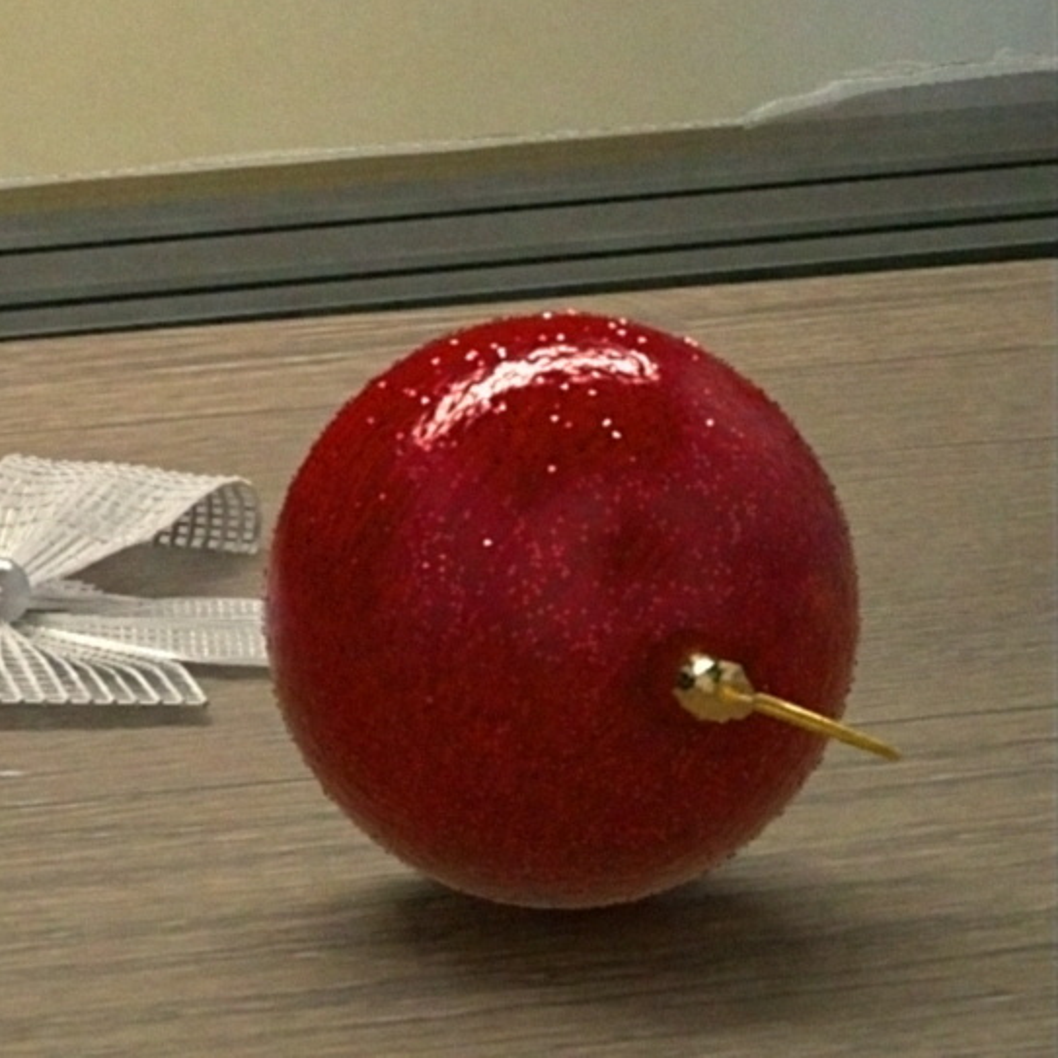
- ok so the red ball ornament seen at (638, 564) and the white bow ornament seen at (65, 651), which one is further away from the camera in this shot
Options: the red ball ornament | the white bow ornament
- the white bow ornament
- How wide does the hand have to open to take the red ball ornament seen at (638, 564)?
Options: 0.192 m | 0.044 m | 0.071 m | 0.117 m
- 0.044 m
